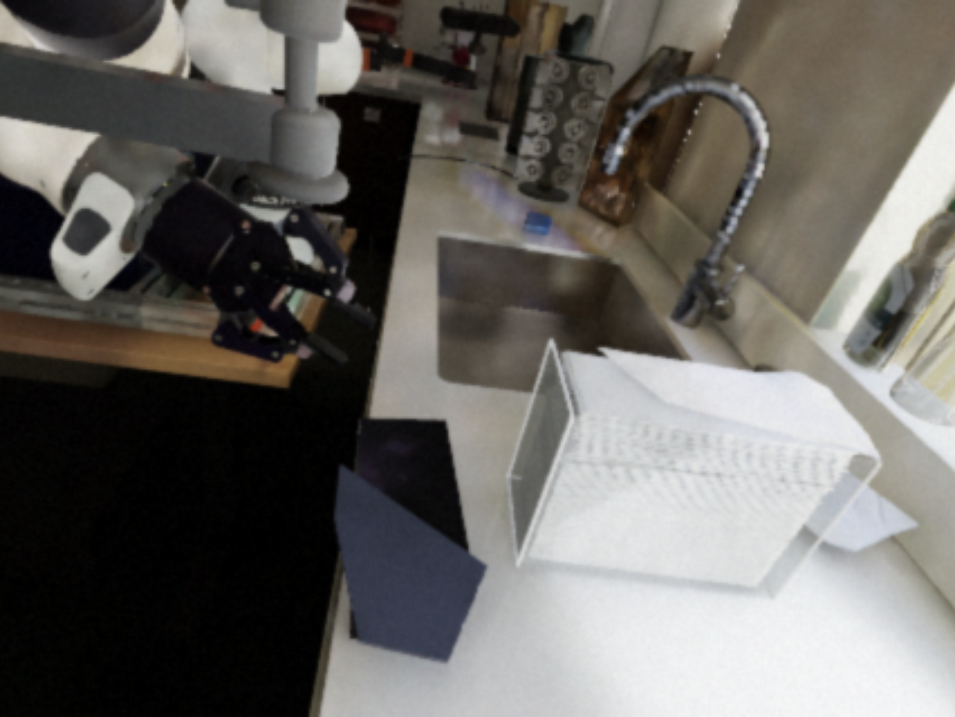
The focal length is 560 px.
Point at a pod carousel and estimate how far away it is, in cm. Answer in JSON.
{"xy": [552, 110], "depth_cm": 142.8}
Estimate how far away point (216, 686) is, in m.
1.167
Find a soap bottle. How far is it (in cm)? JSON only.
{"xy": [913, 281], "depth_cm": 66.4}
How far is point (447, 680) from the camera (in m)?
0.408
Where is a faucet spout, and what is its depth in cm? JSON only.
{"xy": [718, 90], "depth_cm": 81.9}
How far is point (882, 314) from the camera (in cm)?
69.7
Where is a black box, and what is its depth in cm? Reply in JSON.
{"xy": [406, 480], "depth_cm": 48.3}
